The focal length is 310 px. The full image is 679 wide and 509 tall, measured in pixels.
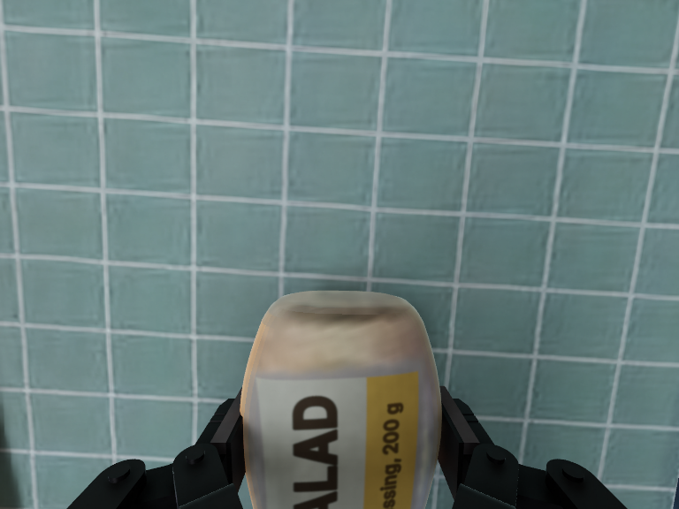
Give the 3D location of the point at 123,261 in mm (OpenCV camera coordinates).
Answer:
(-117, 4, 170)

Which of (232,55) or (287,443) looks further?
(232,55)

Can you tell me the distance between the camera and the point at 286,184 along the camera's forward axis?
165 mm

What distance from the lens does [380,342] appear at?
0.103 m

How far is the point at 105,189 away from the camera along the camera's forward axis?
16.5 cm

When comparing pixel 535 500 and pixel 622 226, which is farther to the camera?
pixel 622 226

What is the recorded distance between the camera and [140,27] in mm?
155

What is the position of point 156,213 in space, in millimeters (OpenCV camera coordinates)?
(-97, -22, 167)

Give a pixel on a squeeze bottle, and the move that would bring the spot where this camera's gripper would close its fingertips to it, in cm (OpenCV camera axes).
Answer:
(303, 419), offset (-1.4, -1.1, -3.5)

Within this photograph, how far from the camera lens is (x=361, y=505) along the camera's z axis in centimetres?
10.8

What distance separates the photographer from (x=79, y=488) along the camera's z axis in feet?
0.614

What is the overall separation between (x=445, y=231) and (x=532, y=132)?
67mm

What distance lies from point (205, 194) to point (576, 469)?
181mm

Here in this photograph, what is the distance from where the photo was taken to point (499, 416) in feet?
0.596

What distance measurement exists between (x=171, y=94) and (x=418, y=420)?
0.185 m

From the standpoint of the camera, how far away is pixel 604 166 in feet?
0.538

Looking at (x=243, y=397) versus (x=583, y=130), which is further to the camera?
(x=583, y=130)

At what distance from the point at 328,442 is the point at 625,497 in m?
0.211
